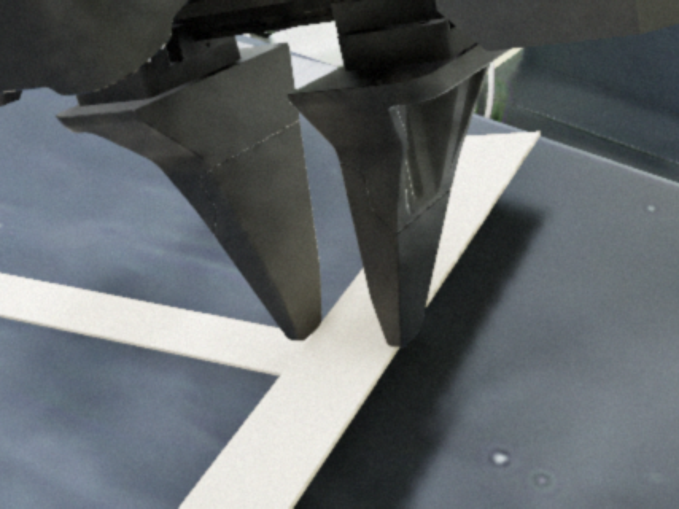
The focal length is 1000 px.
- What depth would a depth sensor at the camera report for the narrow beige cardboard offcut at pixel (166, 330) (cm)?
- About 29cm.
- From the camera's viewpoint, is point (388, 201) closer in than point (360, 326)?
- Yes.
- What's the distance from my viewpoint to point (371, 2) (cm)?
- About 20cm.
- Please compare point (105, 463) and point (134, 121) and say which is nearer to the camera.
- Point (134, 121).
